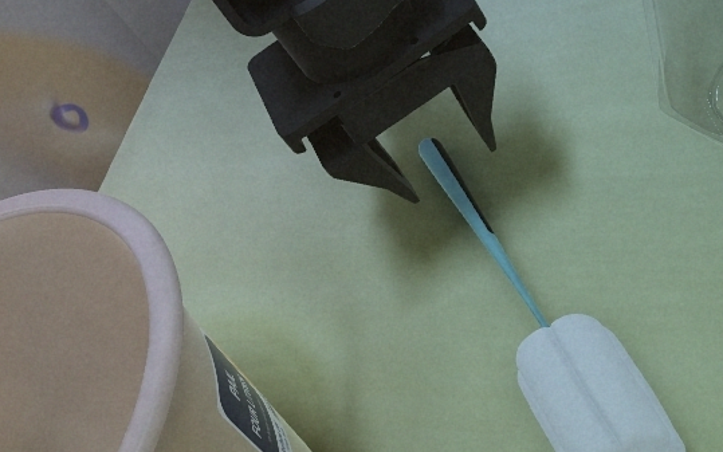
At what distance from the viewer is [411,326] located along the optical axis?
0.59 meters

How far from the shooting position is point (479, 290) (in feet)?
1.90

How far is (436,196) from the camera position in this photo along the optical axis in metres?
0.63

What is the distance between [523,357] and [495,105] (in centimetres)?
20.5

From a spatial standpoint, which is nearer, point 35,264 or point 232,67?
point 35,264

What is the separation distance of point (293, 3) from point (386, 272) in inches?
7.64

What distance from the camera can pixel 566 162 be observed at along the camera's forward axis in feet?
1.97

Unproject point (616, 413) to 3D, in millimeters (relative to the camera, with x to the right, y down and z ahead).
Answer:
(97, 72, 445)

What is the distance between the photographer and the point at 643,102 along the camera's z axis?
600 millimetres

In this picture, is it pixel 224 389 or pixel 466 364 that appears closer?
pixel 224 389

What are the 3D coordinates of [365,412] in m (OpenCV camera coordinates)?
(0.002, 0.091, 0.568)

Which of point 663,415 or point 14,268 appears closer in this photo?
point 663,415

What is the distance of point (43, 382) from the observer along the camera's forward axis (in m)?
0.56

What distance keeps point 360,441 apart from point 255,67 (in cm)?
18.5

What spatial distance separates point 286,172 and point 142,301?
209mm

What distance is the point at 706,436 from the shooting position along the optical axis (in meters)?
0.48

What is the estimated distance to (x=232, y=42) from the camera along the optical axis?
814mm
